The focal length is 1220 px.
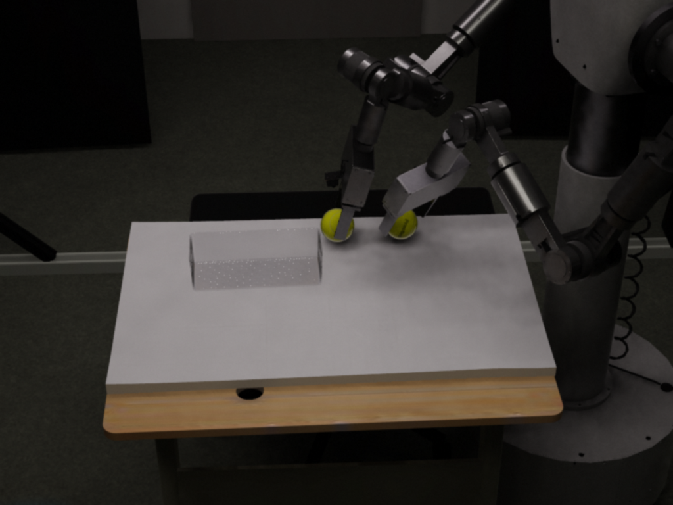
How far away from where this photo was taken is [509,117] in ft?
7.335

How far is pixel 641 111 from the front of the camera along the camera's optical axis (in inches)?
92.13

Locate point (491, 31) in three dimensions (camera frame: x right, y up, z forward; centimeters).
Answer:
(32.8, 46.7, 258.4)

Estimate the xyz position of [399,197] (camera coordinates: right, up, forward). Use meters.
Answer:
(0.119, 0.104, 2.313)

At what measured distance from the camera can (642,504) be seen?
2.750 meters

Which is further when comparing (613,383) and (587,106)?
(613,383)

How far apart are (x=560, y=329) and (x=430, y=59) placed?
642mm

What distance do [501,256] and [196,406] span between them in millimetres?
707

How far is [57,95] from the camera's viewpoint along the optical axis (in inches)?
158.85

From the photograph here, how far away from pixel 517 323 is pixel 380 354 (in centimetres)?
27.4

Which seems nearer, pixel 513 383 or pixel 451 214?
pixel 513 383

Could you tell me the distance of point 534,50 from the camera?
4.023 metres

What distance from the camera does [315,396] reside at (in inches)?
84.47

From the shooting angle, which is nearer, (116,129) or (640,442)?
(640,442)

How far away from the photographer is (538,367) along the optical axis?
2.175 metres

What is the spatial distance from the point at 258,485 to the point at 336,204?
585 millimetres

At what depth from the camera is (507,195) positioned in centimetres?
217.0
